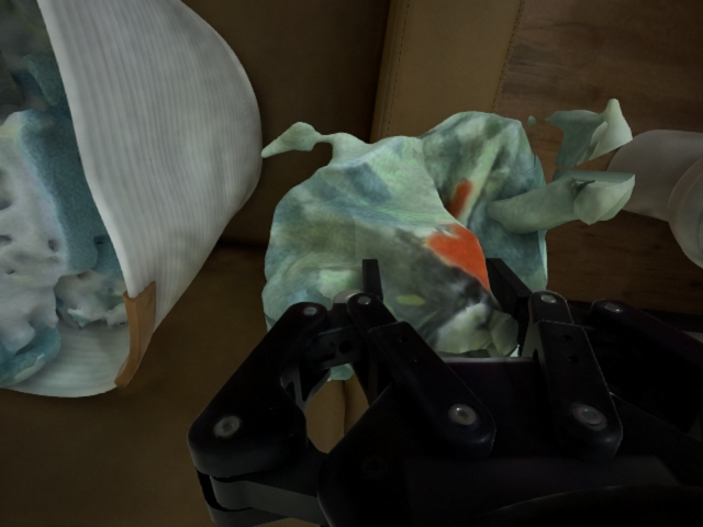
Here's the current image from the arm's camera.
What's the extra depth of the white woven hamper @ column 200, row 108 beyond the spot at pixel column 620, row 326?
=> 0.250 m
Is the camera closer to the spot at pixel column 248, row 313 than to the spot at pixel column 116, row 249?
=> nope
Estimate the distance from the camera to the spot at pixel column 517, row 222.
=> 0.173 m
Estimate depth: the spot at pixel column 687, row 249.
=> 0.702 m
